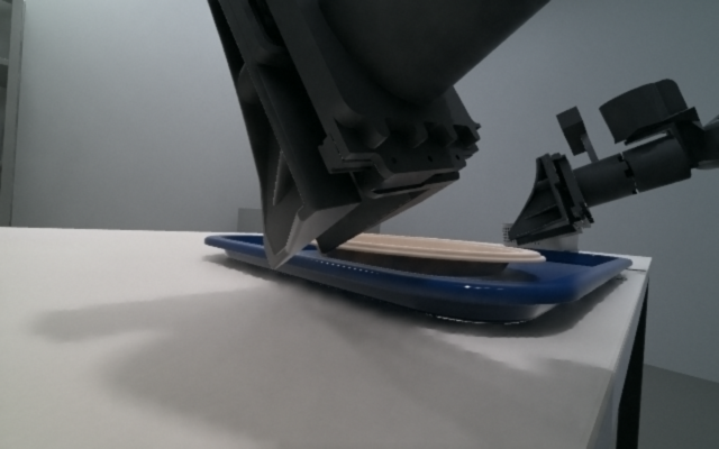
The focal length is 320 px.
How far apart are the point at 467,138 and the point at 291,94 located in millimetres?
71

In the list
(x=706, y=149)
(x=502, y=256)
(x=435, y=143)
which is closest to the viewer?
(x=435, y=143)

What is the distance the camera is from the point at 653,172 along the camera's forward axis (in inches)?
14.71

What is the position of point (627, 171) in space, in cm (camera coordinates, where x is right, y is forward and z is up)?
(33.2, 39.4, 6.6)

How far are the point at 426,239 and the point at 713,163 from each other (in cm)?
35.0

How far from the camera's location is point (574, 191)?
0.410 metres

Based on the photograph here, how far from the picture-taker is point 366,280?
5.49 inches

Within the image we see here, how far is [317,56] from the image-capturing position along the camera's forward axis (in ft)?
0.279

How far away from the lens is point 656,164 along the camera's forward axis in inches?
14.58

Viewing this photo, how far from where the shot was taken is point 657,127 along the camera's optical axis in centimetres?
37.7

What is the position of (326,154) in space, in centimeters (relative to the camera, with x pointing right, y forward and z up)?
(-0.9, 8.9, 2.0)

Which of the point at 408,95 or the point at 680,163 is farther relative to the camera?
the point at 680,163

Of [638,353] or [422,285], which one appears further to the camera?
[638,353]

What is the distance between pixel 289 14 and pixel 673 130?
1.553 ft

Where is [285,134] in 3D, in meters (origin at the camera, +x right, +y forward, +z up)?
(-0.022, 0.097, 0.028)

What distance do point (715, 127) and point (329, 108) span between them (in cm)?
49.6

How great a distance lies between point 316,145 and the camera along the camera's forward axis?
10.3 centimetres

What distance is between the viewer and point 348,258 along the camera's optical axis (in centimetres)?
23.7

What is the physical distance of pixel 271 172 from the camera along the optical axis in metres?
0.139

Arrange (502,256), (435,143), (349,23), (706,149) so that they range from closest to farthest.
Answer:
1. (349,23)
2. (435,143)
3. (502,256)
4. (706,149)

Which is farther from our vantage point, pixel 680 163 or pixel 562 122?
pixel 562 122

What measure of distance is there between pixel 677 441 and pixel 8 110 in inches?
119.37

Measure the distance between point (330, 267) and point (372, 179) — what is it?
0.068 meters
